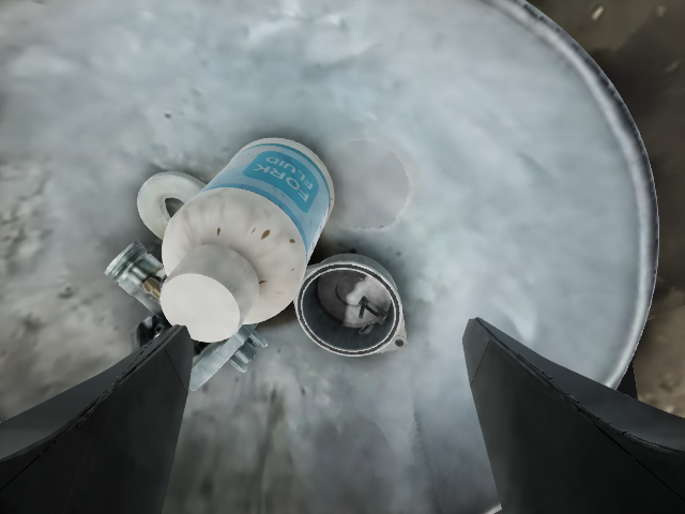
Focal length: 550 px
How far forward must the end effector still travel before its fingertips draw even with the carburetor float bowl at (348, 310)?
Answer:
9.1 cm
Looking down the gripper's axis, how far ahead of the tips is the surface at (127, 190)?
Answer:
13.2 cm
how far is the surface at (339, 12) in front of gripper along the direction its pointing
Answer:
11.4 cm
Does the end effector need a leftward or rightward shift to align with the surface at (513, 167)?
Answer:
right
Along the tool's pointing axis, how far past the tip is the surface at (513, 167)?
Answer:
8.9 cm
